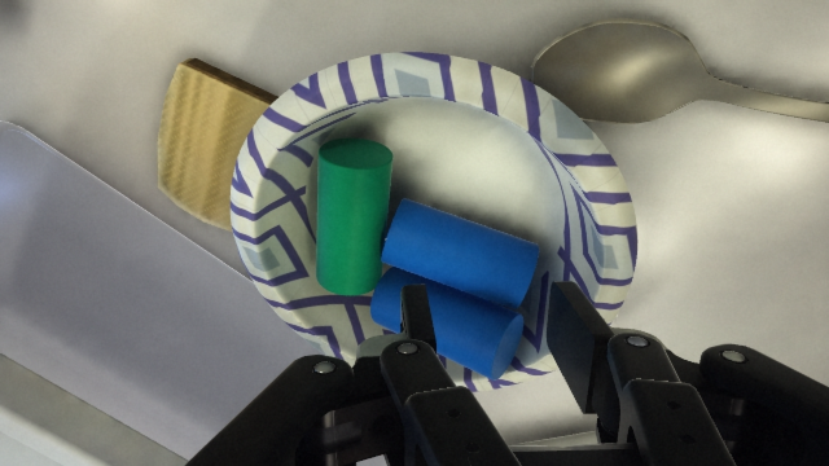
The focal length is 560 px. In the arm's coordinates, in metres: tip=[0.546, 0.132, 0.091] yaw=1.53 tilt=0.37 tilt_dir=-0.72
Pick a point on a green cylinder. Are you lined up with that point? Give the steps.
Green cylinder: pixel (347, 174)
Spot straight below the gripper: (503, 194)
Gap right in the picture ≈ -0.055 m
Gap up in the picture ≈ 0.019 m
Picture right, in the arm's axes = (cos(yaw), sin(yaw)) = (cos(1.53), sin(1.53)) = (0.041, 0.999)
Picture up, in the arm's axes = (-sin(yaw), cos(yaw)) = (-0.999, 0.041)
Move = gap right × picture right + gap up × picture up = -0.055 × (0.041, 0.999) + 0.019 × (-0.999, 0.041) = (-0.021, -0.054) m
New position = tip + move = (0.546, 0.132) + (-0.021, -0.054) = (0.525, 0.078) m
Distance to move = √((-0.021)² + (-0.054)²) = 0.058 m
Lined up (within 0.02 m)? 0.058 ≥ 0.02, so no
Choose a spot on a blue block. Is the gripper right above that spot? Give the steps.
Blue block: pixel (415, 236)
Spot straight below the gripper: (503, 194)
Gap right in the picture ≈ -0.032 m
Gap up in the picture ≈ -0.008 m
Picture right, in the arm's axes = (cos(yaw), sin(yaw)) = (cos(1.53), sin(1.53)) = (0.041, 0.999)
Picture up, in the arm's axes = (-sin(yaw), cos(yaw)) = (-0.999, 0.041)
Move = gap right × picture right + gap up × picture up = -0.032 × (0.041, 0.999) + (-0.008) × (-0.999, 0.041) = (0.007, -0.032) m
New position = tip + move = (0.546, 0.132) + (0.007, -0.032) = (0.553, 0.100) m
Distance to move = √(0.007² + (-0.032)²) = 0.033 m
Lined up (within 0.02 m)? 0.033 ≥ 0.02, so no
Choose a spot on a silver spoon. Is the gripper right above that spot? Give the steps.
Silver spoon: pixel (586, 56)
Spot straight below the gripper: (503, 194)
Gap right in the picture ≈ 0.023 m
Gap up in the picture ≈ 0.060 m
Picture right, in the arm's axes = (cos(yaw), sin(yaw)) = (cos(1.53), sin(1.53)) = (0.041, 0.999)
Picture up, in the arm's axes = (-sin(yaw), cos(yaw)) = (-0.999, 0.041)
Move = gap right × picture right + gap up × picture up = 0.023 × (0.041, 0.999) + 0.060 × (-0.999, 0.041) = (-0.059, 0.025) m
New position = tip + move = (0.546, 0.132) + (-0.059, 0.025) = (0.487, 0.157) m
Distance to move = √((-0.059)² + 0.025²) = 0.064 m
Lined up (within 0.02 m)? 0.064 ≥ 0.02, so no
